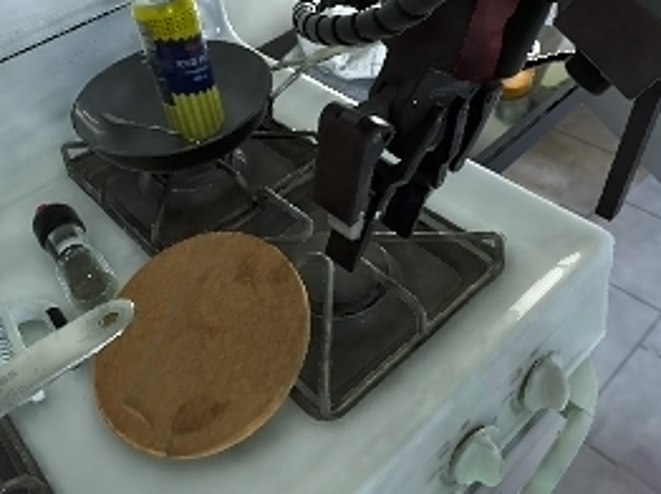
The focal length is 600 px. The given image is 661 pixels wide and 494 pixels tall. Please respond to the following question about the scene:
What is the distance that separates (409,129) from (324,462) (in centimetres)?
24.3

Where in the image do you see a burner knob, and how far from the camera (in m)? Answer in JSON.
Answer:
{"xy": [485, 439], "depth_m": 0.452}

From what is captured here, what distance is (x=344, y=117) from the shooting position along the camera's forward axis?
0.854 feet

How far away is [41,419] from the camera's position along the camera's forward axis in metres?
0.45

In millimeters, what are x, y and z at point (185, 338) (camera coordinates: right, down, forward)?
(-112, 70, 448)

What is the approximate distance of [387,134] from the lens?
0.27m

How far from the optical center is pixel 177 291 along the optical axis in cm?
47.3

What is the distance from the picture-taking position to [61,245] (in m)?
0.52

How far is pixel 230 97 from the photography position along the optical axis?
65.3 cm

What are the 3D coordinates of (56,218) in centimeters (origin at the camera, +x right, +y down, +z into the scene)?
(-25.5, -2.7, 54.0)

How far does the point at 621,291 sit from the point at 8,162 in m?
1.47

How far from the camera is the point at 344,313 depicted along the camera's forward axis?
513mm

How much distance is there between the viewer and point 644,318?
1524 millimetres

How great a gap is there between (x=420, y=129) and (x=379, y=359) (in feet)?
0.79

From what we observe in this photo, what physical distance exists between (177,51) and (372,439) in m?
0.37

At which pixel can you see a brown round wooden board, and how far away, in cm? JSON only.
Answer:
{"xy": [187, 384], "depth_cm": 42.8}
